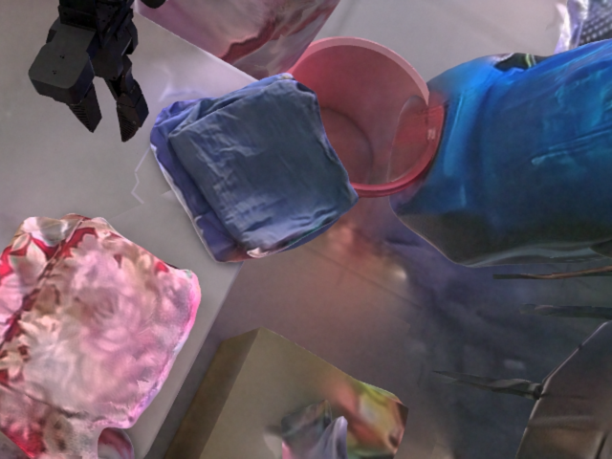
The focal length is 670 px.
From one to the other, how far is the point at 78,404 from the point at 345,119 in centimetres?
129.2

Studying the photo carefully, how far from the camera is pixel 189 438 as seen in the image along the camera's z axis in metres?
1.32

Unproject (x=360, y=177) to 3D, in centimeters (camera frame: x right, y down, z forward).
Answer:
(15.2, -14.4, 186.1)

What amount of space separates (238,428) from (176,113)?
54.0 centimetres

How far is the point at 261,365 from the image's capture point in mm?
1183

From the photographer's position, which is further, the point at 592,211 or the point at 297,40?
the point at 592,211

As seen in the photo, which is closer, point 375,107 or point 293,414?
point 293,414

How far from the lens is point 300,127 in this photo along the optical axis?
965 millimetres

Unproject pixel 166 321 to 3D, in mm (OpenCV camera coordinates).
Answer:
(-171, 114, 823)

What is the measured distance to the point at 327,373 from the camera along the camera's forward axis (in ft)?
3.99

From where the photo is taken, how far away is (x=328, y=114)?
187.5cm

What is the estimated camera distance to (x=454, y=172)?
155.9 centimetres

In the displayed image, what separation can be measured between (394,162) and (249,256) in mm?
775

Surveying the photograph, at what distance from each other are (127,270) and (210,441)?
0.44 m

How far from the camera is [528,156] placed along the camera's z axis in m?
1.41

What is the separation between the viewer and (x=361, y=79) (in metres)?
1.74

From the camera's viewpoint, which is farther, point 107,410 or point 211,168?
point 211,168
